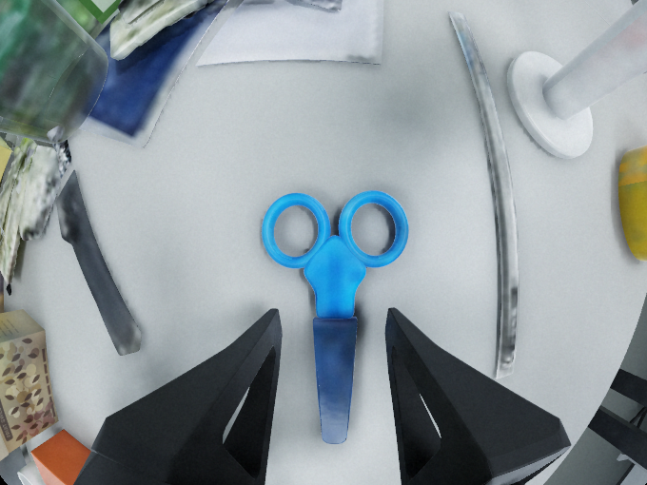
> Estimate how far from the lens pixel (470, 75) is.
Pixel (470, 75) sits 0.119 metres from the camera.
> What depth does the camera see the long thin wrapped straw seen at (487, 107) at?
The photo places the long thin wrapped straw seen at (487, 107) at a depth of 0.115 metres.
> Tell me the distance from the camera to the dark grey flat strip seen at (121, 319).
The distance from the camera to the dark grey flat strip seen at (121, 319) is 0.127 metres.
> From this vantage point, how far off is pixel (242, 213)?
Seen from the camera, pixel (242, 213) lies at a depth of 0.126 metres.
